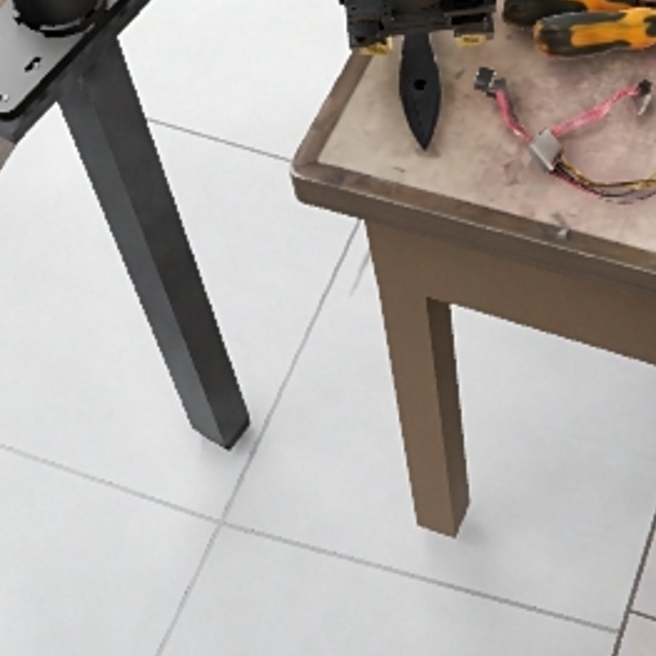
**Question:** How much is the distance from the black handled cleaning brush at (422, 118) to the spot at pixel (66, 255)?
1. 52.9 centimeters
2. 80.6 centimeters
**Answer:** 2

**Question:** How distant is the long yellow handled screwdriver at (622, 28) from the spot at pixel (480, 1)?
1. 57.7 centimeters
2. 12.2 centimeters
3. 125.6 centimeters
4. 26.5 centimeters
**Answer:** 2

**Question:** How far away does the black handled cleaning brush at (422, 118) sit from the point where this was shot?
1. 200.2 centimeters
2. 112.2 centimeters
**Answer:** 2

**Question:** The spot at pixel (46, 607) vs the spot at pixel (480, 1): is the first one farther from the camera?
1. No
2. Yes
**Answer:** 2

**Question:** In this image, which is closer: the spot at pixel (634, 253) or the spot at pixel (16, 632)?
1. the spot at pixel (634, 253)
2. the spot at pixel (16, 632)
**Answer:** 1

